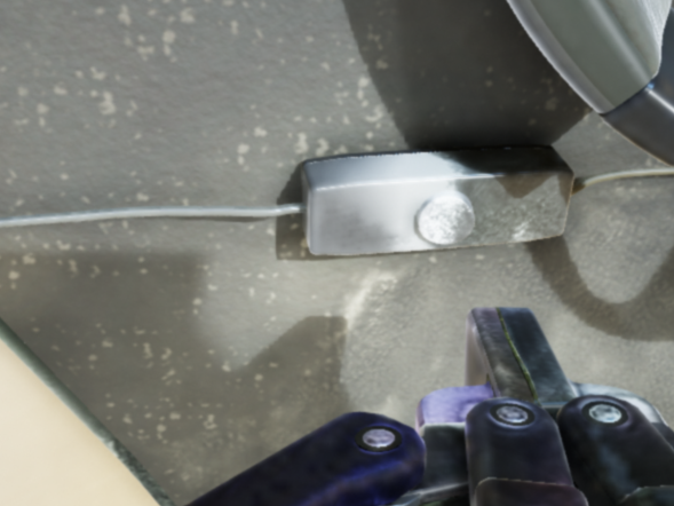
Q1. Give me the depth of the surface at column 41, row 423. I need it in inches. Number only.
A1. 9.2

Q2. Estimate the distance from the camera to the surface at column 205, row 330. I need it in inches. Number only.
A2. 8.7

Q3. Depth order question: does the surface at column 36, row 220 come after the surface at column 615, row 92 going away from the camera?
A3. Yes.

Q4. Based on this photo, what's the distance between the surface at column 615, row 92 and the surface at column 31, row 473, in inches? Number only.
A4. 6.9

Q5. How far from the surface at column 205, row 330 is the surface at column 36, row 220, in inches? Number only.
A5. 2.0

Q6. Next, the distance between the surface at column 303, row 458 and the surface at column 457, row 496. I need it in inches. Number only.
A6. 0.8

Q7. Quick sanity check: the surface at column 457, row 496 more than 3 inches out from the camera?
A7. Yes.

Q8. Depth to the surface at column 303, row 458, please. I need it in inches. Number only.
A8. 4.4

